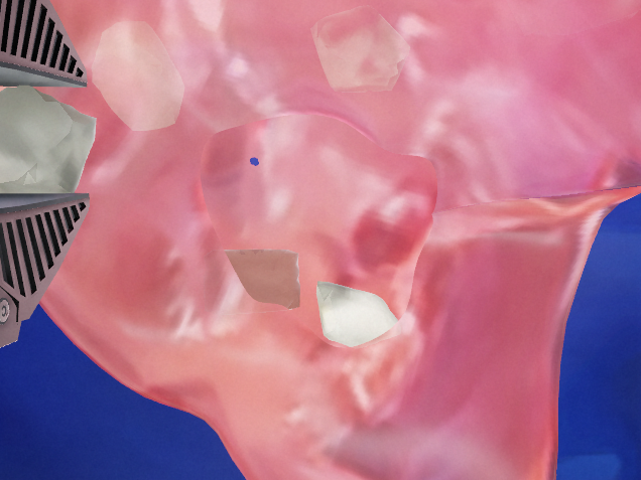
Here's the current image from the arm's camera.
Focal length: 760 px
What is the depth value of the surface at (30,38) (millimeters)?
167
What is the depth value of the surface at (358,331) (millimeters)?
270
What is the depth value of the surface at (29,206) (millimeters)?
169
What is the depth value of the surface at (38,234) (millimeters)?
173
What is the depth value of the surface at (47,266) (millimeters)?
181
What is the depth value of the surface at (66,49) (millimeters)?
187
